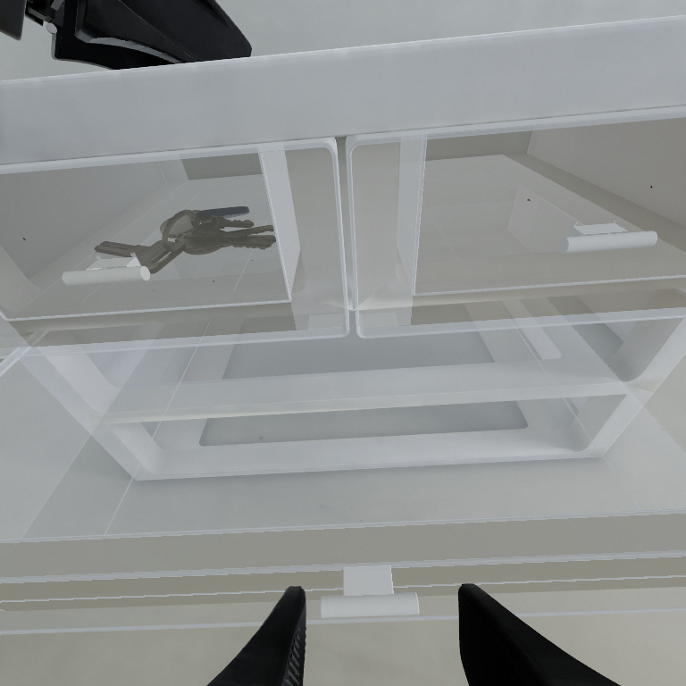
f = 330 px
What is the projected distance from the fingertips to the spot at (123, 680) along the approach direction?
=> 7.7 centimetres.
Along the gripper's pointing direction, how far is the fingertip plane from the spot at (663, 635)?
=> 7.3 centimetres.
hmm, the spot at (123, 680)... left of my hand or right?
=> Left.
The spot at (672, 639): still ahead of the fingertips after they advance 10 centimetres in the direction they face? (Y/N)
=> N.
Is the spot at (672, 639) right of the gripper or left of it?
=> Right.
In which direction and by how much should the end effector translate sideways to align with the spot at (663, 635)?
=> 15.1 centimetres to the right.
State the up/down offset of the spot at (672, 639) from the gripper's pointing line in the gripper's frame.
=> 6.1 centimetres down.
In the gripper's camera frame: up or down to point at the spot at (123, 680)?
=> Down.
